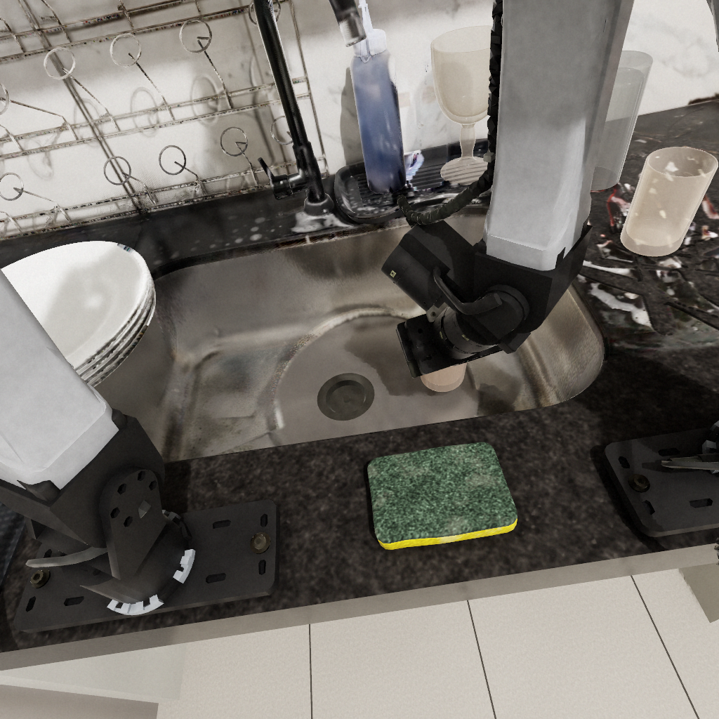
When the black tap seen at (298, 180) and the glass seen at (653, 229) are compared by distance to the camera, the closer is the glass.
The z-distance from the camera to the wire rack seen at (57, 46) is 570 mm.
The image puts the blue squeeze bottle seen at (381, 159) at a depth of 620 mm.
